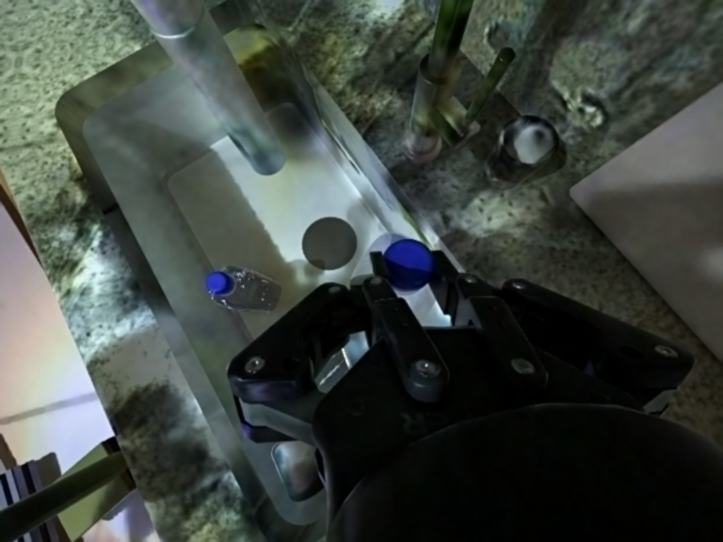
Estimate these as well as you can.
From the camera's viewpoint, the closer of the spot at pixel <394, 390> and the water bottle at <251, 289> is the spot at pixel <394, 390>.
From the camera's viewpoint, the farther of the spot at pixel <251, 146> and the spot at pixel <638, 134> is the spot at pixel <638, 134>.
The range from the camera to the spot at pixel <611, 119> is 27.4 centimeters.
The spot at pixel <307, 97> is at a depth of 51.7 centimeters.
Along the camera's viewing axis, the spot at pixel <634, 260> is 30.9 centimeters out.
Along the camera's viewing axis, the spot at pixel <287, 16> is 40.5 centimeters out.
